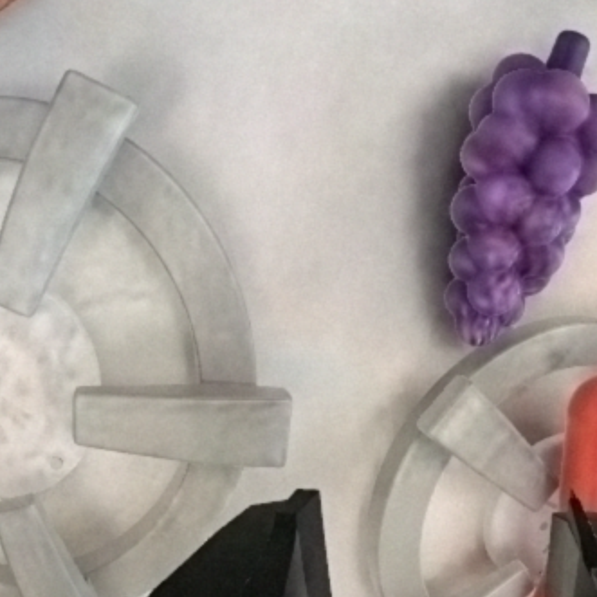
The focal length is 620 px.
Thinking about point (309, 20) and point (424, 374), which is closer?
point (309, 20)

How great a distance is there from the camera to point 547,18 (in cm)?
15.6

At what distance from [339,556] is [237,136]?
11.8 cm

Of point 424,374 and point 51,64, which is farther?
point 424,374

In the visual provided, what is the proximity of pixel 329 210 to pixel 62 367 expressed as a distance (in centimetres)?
7.4

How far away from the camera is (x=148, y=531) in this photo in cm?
14.4

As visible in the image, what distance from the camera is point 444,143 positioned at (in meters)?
0.156

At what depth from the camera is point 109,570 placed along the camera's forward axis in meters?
0.143

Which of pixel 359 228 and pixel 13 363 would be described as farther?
pixel 359 228

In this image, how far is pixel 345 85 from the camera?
5.81 inches

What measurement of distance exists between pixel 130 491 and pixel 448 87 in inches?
5.24

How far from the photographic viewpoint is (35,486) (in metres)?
0.136

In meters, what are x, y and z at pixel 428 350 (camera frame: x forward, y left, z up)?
(0.165, -0.035, -0.014)

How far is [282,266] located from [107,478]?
0.228 feet

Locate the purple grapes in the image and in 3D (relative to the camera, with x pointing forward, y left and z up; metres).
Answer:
[525, 146], at (0.127, -0.049, 0.034)

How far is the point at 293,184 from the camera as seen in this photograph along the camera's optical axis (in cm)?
14.9

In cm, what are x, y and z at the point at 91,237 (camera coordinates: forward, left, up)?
(13.9, 4.9, 1.4)

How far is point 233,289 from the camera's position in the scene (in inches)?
5.51
